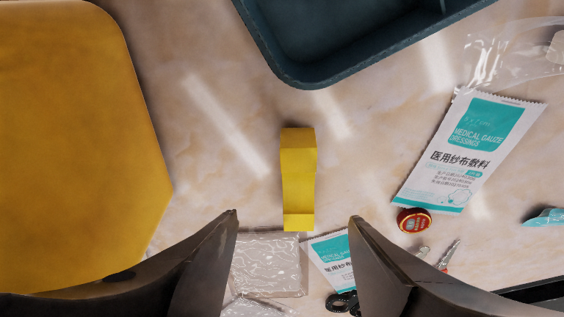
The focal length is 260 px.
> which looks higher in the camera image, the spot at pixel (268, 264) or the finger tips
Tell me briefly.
The finger tips are higher in the camera image.
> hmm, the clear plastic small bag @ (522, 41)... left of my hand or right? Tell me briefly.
Right, judging by the image.
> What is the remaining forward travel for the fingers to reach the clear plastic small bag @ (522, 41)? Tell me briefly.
About 6.1 centimetres along the axis.
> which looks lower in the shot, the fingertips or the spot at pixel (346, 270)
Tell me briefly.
The spot at pixel (346, 270) is lower in the shot.
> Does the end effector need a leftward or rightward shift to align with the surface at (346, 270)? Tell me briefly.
My answer: right.
